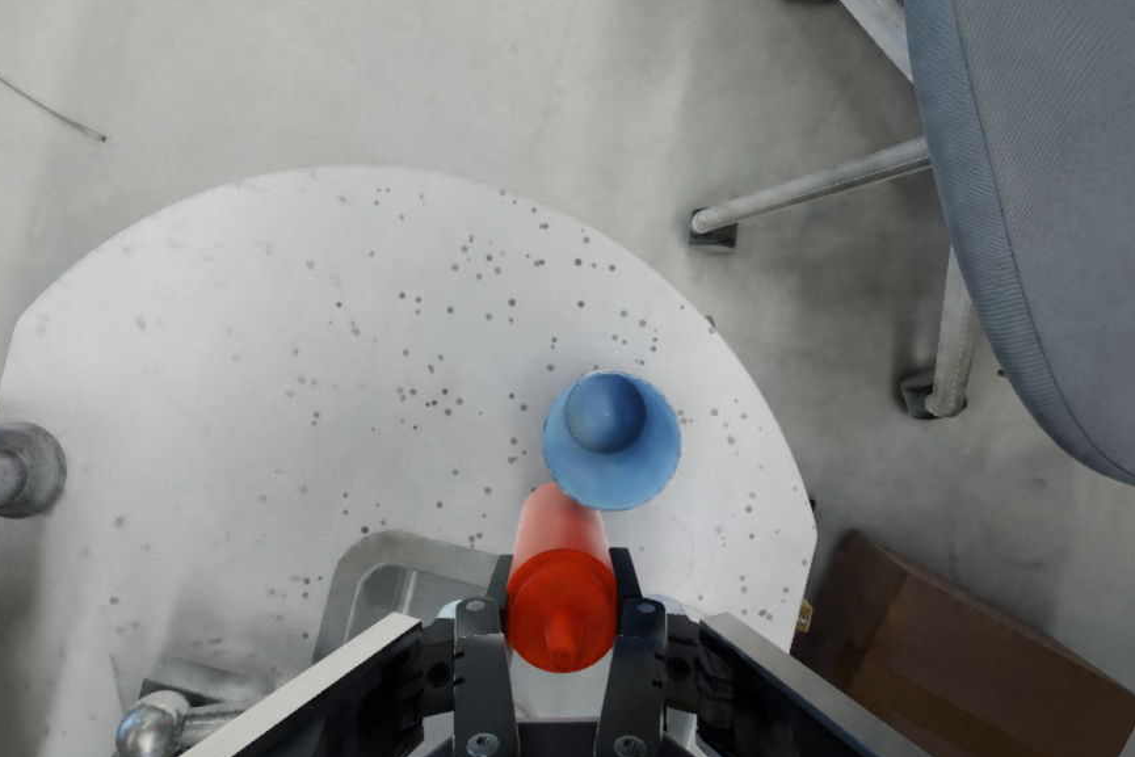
Based on this photo, what's the distance between the chair near x=1073, y=131 and the red sauce bottle near x=570, y=583? Round it. -> 42 cm.
With the gripper opened to 3 cm, will the blue cup near x=604, y=453 fit between the fingers? Write 1 for yes and 0 for no. -> 0
Is it the chair near x=1073, y=131 or the red sauce bottle near x=570, y=583 that's farther from the camera? -> The chair.
